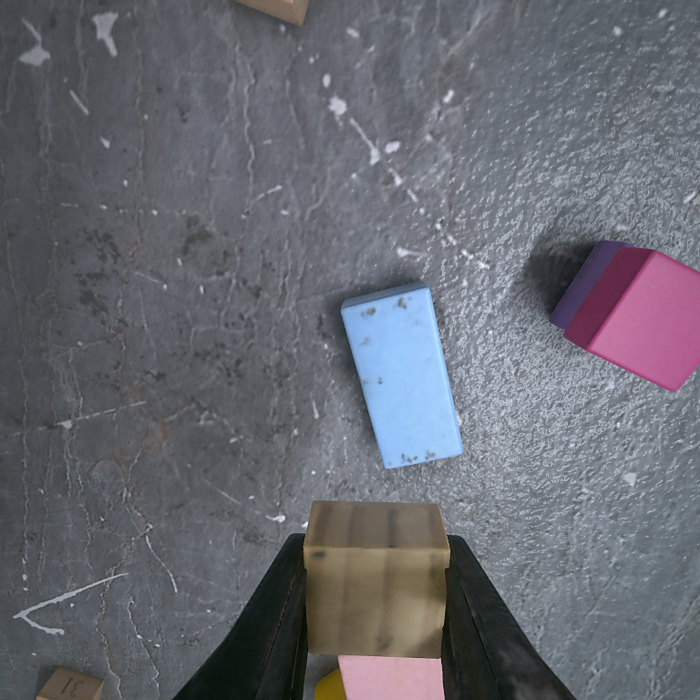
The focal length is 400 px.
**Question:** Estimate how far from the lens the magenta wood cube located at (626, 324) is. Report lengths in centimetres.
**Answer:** 10.8 cm

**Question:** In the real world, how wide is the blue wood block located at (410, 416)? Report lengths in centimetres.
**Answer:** 2.8 cm

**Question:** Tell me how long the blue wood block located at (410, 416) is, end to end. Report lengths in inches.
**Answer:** 2.4 in

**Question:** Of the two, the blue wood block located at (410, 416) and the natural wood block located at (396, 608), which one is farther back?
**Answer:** the blue wood block

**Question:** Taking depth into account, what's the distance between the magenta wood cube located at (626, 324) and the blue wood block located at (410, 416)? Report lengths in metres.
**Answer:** 0.068 m

